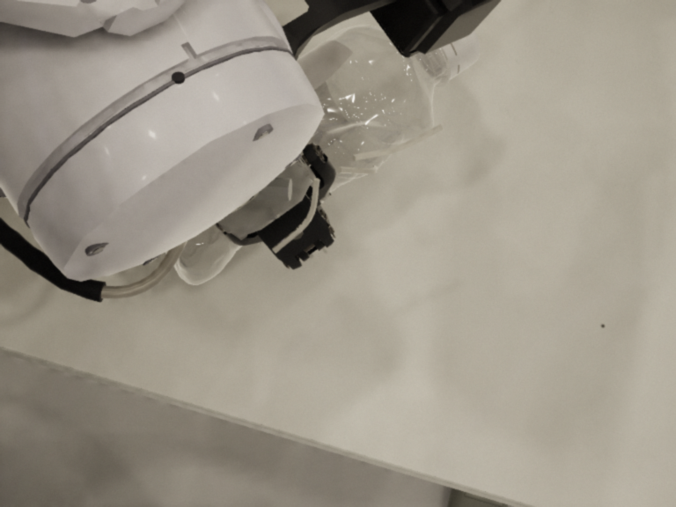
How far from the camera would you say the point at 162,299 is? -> 57.2 cm.
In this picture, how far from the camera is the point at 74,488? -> 123.6 cm.
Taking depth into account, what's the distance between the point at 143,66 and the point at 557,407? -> 38.7 cm.
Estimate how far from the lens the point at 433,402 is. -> 57.3 cm.
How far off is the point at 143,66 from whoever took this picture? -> 24.4 cm.
